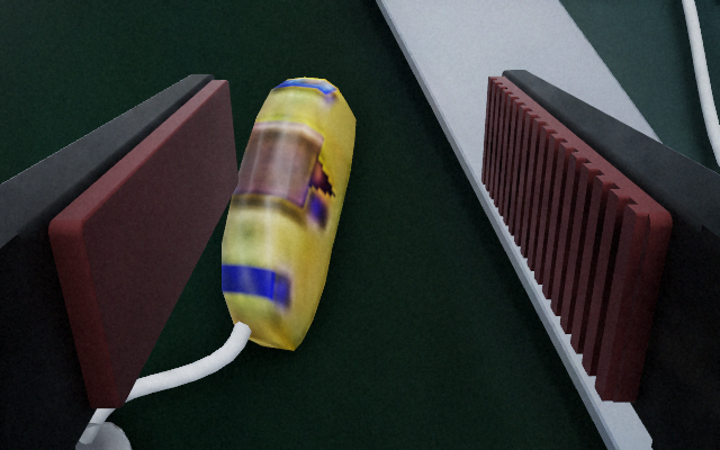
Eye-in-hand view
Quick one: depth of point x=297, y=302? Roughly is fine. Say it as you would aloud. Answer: eighteen centimetres
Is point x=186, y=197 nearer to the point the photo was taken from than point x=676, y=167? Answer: nope
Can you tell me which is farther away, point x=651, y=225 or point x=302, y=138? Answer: point x=302, y=138
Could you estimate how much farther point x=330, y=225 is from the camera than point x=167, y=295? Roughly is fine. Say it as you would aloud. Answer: twelve centimetres
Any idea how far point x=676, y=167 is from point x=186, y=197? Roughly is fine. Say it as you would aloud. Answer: six centimetres
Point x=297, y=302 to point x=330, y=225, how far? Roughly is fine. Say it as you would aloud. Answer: three centimetres
